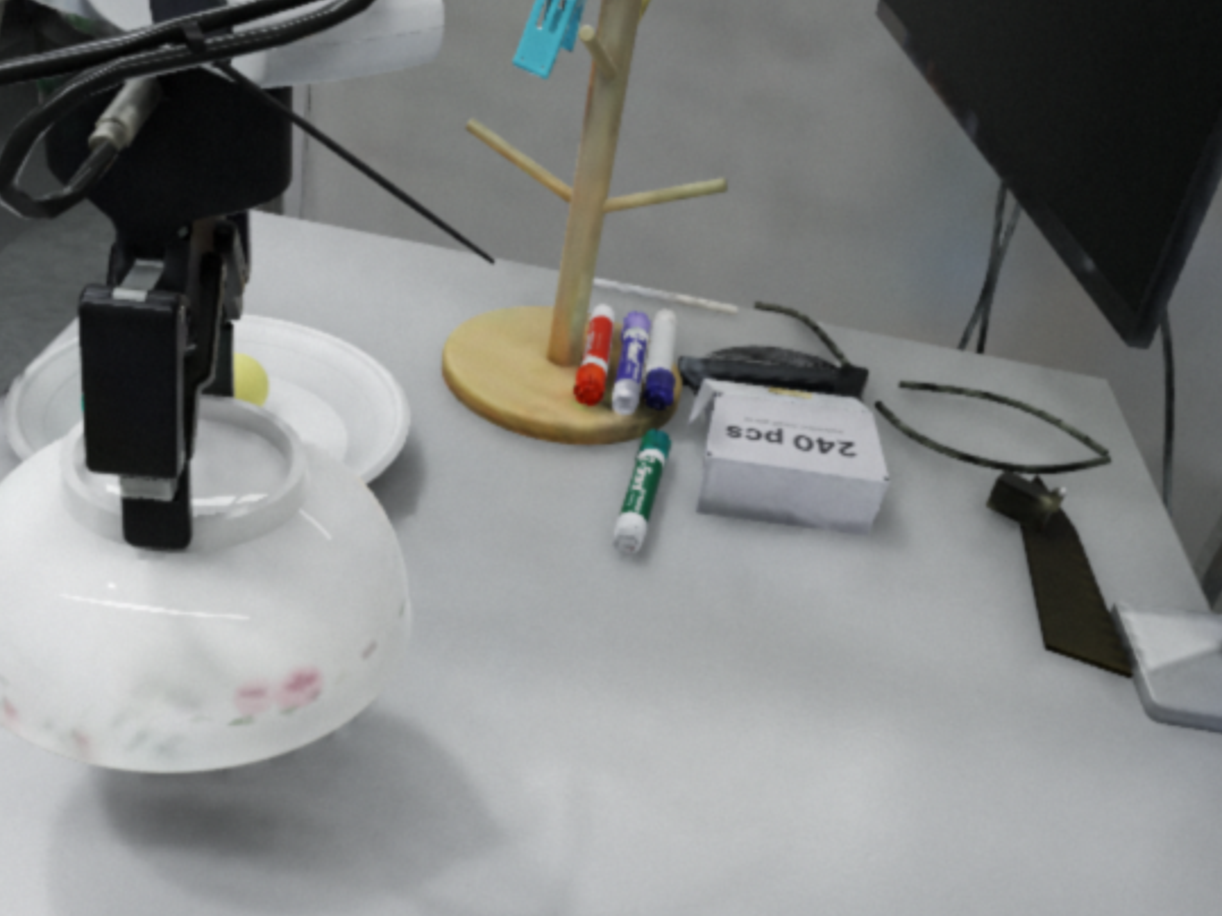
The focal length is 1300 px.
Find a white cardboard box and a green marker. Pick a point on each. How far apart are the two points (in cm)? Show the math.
White cardboard box: at (817, 486), depth ~ 79.6 cm
Green marker: at (633, 533), depth ~ 75.1 cm
Offset in the image plane ~ 11.8 cm
Depth offset = 79.6 - 75.1 = 4.5 cm
Straight-line distance = sqrt(offset in the image plane**2 + depth offset**2) = sqrt(11.8**2 + 4.5**2) = 12.6 cm
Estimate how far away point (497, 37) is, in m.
1.49
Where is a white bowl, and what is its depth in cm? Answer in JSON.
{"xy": [75, 606], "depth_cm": 44.0}
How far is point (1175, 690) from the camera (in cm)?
72.3
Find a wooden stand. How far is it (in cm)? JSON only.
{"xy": [533, 368], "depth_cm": 88.7}
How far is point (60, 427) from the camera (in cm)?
74.8
